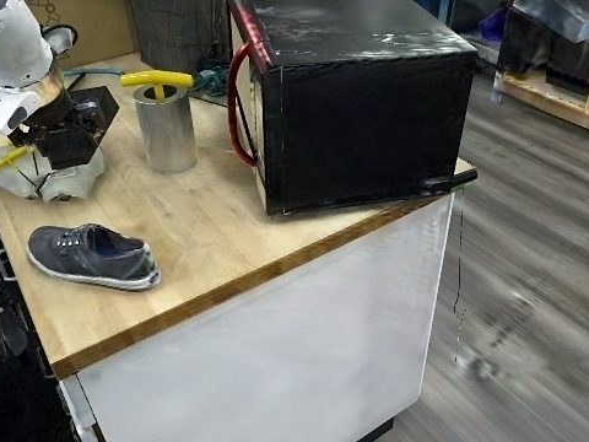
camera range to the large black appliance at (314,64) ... 79.7 cm.
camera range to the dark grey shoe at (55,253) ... 85.6 cm.
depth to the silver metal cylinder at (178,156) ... 108.3 cm.
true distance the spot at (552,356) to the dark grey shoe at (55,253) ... 156.0 cm.
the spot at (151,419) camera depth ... 95.5 cm.
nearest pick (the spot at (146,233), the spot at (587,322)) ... The spot at (146,233).
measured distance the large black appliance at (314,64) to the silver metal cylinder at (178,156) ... 39.6 cm.
